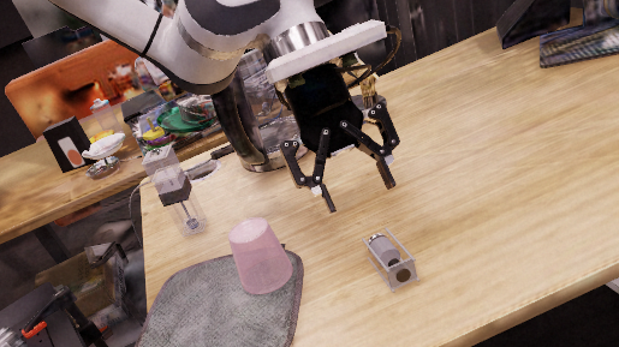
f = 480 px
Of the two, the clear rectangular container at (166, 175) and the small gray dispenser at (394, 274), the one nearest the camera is the small gray dispenser.
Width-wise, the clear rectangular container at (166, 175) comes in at 6 cm.
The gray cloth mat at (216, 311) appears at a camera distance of 65 cm.
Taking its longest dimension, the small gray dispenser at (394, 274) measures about 8 cm.
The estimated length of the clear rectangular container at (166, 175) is 16 cm.
